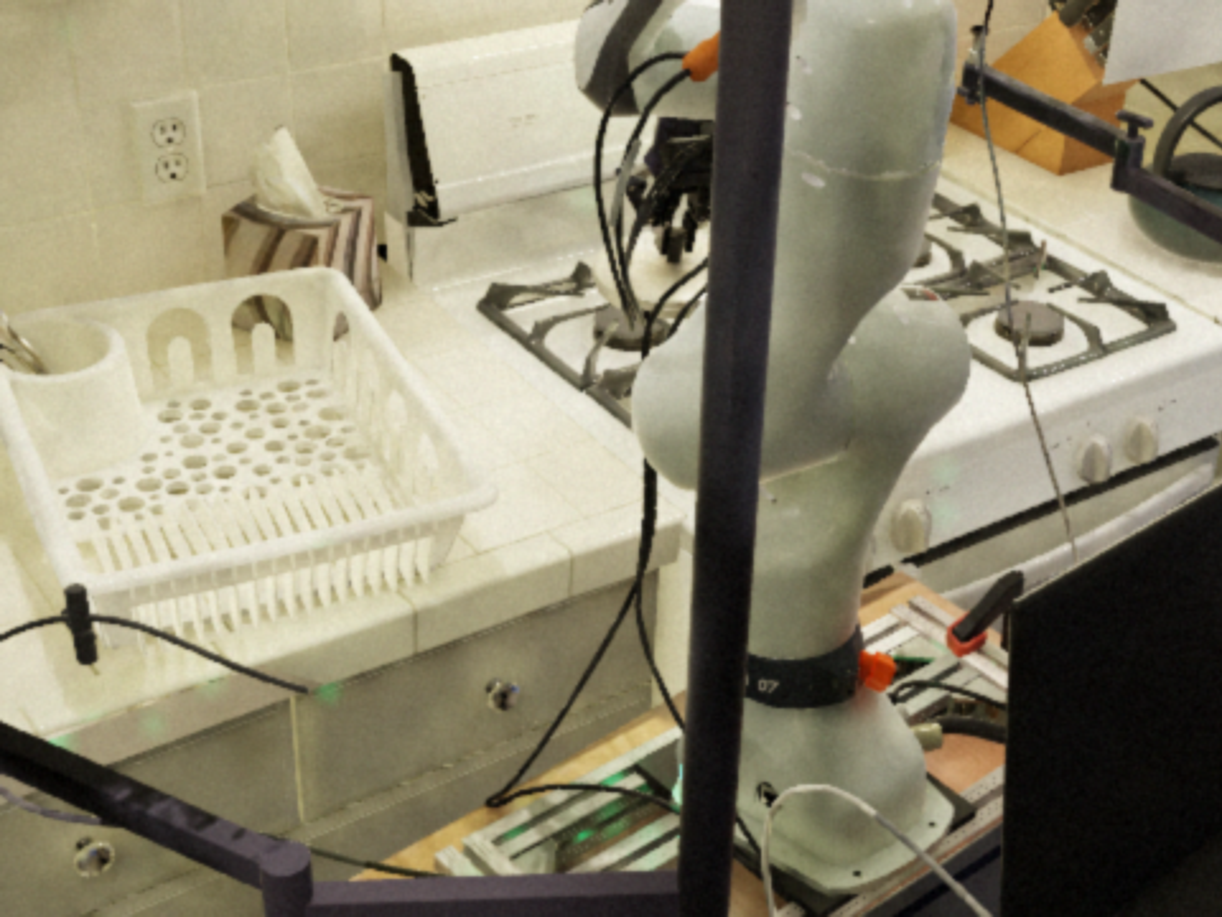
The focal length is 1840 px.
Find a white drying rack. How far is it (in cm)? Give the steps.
Pixel: (57, 452)
Edge pixels: (26, 504), (427, 390)
Size in the image = sqrt((427 - 26)^2 + (504 - 390)^2) = 417 px
Physical size: about 34.6 cm
Distance = focal length * physical size / size in the image = 1840 * 34.6 / 417 = 152.7 cm
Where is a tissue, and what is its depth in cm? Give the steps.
Pixel: (283, 184)
Edge pixels: (259, 140), (297, 216)
Size in the image = sqrt((297 - 259)^2 + (216 - 140)^2) = 85 px
Physical size: about 8.2 cm
Distance = focal length * physical size / size in the image = 1840 * 8.2 / 85 = 177.5 cm
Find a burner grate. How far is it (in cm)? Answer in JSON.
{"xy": [1162, 327], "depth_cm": 210.2}
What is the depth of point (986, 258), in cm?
229.9
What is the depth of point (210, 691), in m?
1.467
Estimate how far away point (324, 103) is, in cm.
198.2
